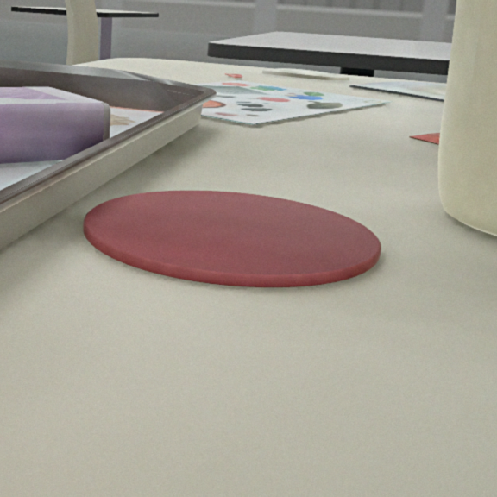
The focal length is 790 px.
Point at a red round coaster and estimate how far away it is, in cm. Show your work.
Pixel: (273, 228)
Edge pixels: (82, 225), (380, 252)
Apparent span = √((380 - 82)² + (252 - 225)²) = 299 px
True span ≈ 8.7 cm
Depth = focal length × true span / apparent span = 790 × 8.7 / 299 = 23.0 cm
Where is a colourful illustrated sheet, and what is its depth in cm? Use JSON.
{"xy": [230, 104], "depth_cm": 53.7}
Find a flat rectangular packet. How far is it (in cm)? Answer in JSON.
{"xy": [426, 88], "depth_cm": 68.6}
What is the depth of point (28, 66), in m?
0.507
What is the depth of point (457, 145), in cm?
26.5
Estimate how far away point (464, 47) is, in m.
0.259
